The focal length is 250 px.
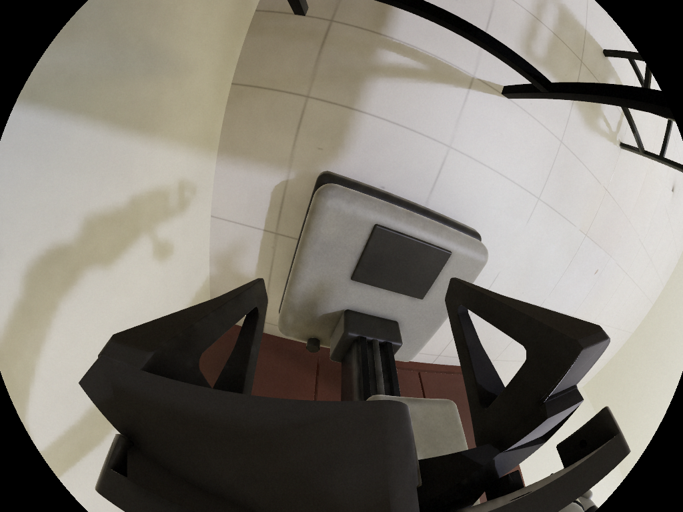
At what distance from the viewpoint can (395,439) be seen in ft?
0.092

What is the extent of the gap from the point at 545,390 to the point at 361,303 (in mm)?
580

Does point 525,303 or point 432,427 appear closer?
point 525,303

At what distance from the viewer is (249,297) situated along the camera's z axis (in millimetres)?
94

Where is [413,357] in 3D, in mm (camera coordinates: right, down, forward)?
(237, 331, 745)

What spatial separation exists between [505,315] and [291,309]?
609mm

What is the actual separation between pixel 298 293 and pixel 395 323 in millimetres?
270

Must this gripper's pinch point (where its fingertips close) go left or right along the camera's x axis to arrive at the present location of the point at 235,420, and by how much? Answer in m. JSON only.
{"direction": "left", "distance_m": 0.025}

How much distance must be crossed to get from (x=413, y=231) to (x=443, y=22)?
445 mm

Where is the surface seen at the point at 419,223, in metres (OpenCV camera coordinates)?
(0.170, -0.071, 0.523)

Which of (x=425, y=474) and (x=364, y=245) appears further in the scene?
(x=364, y=245)

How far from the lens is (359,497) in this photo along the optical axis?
0.021 meters

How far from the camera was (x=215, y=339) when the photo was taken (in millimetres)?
66

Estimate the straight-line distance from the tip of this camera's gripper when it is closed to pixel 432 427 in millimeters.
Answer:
309

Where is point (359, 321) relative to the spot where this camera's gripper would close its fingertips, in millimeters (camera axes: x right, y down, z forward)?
(37, 147, 485)

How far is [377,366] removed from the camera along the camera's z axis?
498mm

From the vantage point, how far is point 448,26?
0.956 ft

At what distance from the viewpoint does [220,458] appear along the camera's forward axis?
1.00 inches

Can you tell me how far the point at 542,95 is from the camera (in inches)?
13.77

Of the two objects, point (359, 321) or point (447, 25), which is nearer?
point (447, 25)

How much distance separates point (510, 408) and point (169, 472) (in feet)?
0.302

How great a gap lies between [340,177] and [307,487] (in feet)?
1.916

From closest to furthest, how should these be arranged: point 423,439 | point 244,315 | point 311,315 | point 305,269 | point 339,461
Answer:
point 339,461 < point 244,315 < point 423,439 < point 305,269 < point 311,315

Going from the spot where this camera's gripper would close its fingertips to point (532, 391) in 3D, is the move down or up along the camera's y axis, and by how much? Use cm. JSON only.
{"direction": "down", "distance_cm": 2.3}

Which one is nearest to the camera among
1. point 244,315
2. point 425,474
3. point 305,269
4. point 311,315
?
point 425,474

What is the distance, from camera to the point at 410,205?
58.6cm

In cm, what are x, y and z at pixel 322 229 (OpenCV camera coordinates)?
(-4.0, -5.5, 51.7)
